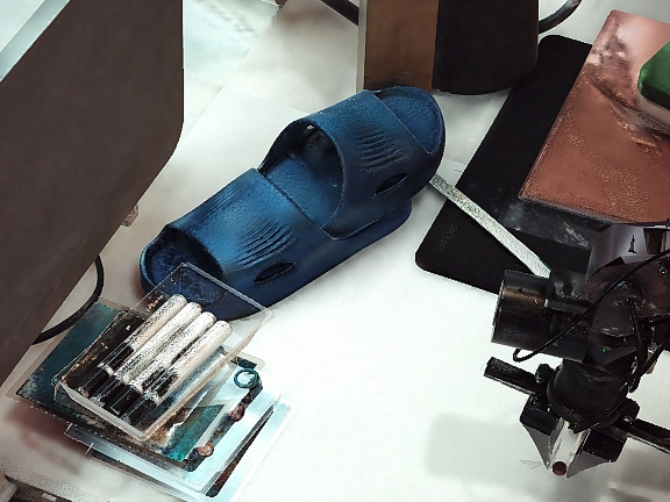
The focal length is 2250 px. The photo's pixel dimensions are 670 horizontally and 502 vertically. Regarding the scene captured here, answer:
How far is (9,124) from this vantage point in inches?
70.67

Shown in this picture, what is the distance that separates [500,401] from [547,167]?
29.3cm

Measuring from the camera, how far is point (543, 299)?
175.5cm

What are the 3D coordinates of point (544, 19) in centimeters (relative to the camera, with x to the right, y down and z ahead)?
(21.1, -23.4, 227.0)

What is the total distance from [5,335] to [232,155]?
364 mm

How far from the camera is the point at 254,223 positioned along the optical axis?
6.710ft

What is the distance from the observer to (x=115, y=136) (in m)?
2.013

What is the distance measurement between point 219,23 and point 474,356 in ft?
1.688

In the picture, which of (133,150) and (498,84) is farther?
(498,84)

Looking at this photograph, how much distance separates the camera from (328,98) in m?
2.259

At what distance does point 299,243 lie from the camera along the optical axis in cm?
204.0

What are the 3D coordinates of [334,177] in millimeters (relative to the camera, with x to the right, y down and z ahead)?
(-1, -69, 2105)

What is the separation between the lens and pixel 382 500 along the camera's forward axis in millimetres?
1909

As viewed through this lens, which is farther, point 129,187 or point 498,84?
point 498,84

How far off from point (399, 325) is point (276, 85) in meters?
0.344

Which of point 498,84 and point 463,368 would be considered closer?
point 463,368

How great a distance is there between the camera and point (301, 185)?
2096 millimetres
